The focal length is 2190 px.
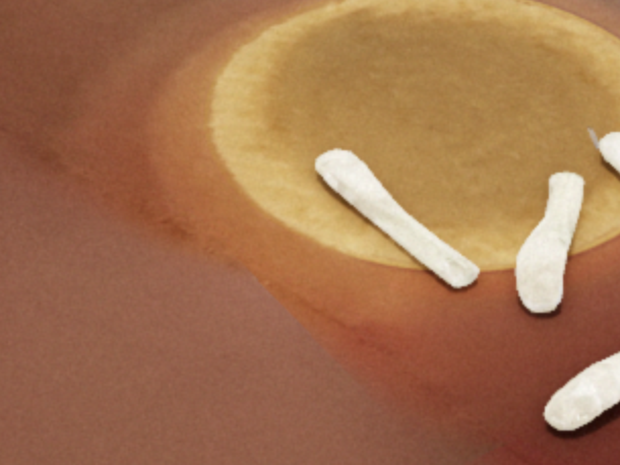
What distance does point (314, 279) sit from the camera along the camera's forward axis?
1.51 metres

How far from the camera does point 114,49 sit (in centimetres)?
172.6

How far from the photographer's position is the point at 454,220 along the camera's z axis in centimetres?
156.8

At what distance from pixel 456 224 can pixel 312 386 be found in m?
0.20

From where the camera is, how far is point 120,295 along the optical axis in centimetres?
149.7

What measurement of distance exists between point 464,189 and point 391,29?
0.21 metres

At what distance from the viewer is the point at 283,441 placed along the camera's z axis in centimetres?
138.9

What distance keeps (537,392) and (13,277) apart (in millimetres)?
370

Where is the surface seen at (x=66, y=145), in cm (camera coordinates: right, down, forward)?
(-18.1, -6.5, 162.9)

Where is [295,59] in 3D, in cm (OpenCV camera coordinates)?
(-1.1, -13.5, 172.0)

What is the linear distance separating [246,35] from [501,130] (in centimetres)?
22.9

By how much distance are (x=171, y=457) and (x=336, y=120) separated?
0.38 metres

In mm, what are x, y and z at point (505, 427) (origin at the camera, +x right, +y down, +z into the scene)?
(126, 125, 1403)

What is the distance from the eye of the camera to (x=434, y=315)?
148.7 cm

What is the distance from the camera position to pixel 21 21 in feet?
5.76

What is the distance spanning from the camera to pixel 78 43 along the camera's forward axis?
173.2 cm

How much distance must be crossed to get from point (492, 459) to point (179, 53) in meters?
0.50

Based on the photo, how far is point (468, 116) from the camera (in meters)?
1.67
